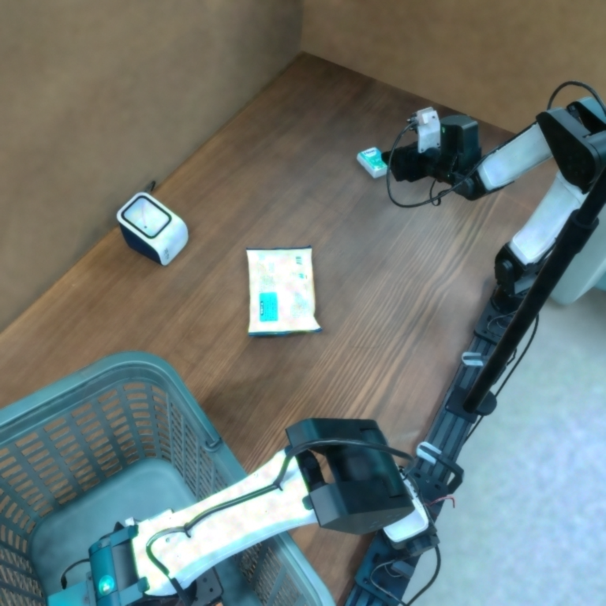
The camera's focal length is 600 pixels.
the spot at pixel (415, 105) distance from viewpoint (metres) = 1.57
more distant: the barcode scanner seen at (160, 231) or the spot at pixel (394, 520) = barcode scanner seen at (160, 231)
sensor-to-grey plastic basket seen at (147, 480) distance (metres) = 0.92
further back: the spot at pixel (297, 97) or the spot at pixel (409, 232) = spot at pixel (297, 97)
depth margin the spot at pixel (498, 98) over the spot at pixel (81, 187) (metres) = 0.38
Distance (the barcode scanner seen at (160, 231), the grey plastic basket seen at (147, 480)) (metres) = 0.48
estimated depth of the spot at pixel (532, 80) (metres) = 1.41
